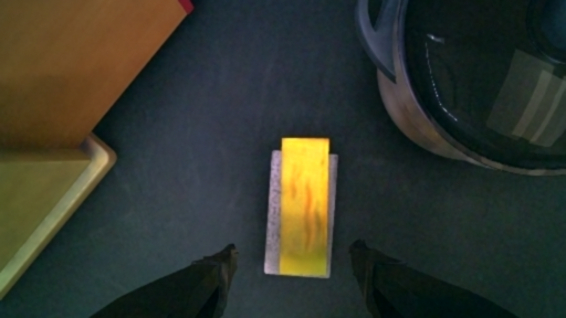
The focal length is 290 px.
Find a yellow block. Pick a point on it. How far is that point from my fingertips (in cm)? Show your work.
Where the fingertips would meet: pixel (293, 250), depth ≈ 14.4 cm
Yellow block: pixel (305, 233), depth ≈ 15.1 cm
Ahead = object depth - fingertip depth = 15.1 - 14.4 = 0.7 cm
Right of the fingertips ≈ 0.7 cm
Down from the fingertips ≈ -0.7 cm
Straight-line distance = √(ahead² + right² + down²) = √(0.7² + 0.7² + (-0.7)²) = 1.2 cm
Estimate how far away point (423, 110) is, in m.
0.119
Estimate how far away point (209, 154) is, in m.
0.182
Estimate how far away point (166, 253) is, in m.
0.183
